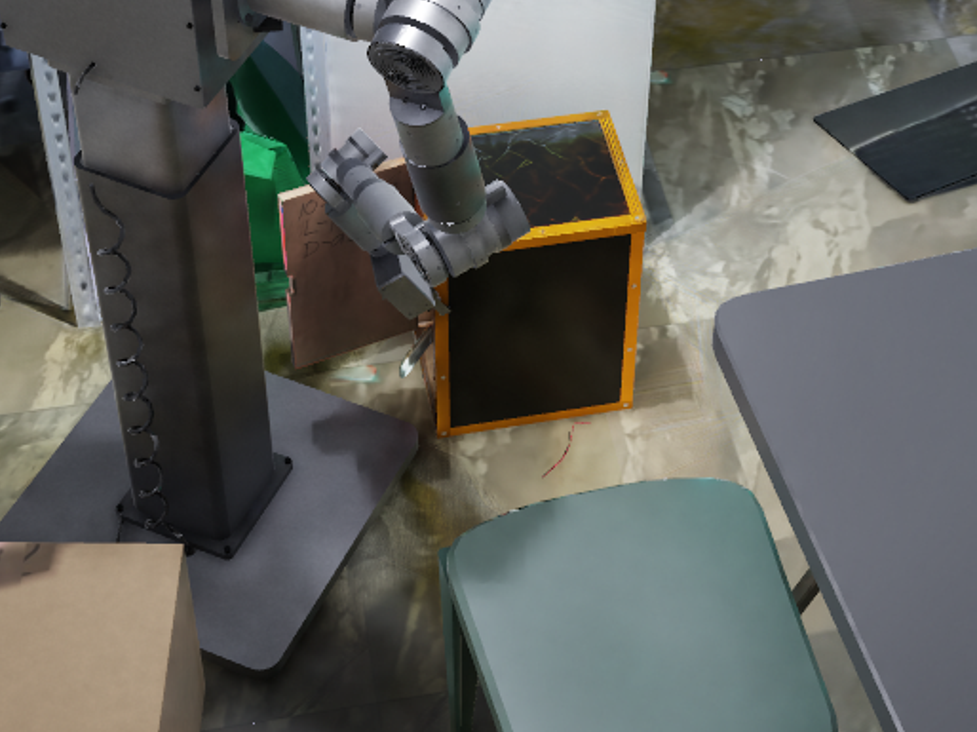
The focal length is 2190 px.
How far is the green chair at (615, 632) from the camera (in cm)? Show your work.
Physical span ~ 46.3 cm
Edge pixels: (444, 645), (801, 619)
Apparent span = sqrt((801 - 444)**2 + (645 - 619)**2) = 358 px
Distance = focal length * physical span / apparent span = 2190 * 46.3 / 358 = 283.2 cm
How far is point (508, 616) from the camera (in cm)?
261.5
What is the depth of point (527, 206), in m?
3.149
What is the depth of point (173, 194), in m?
2.692
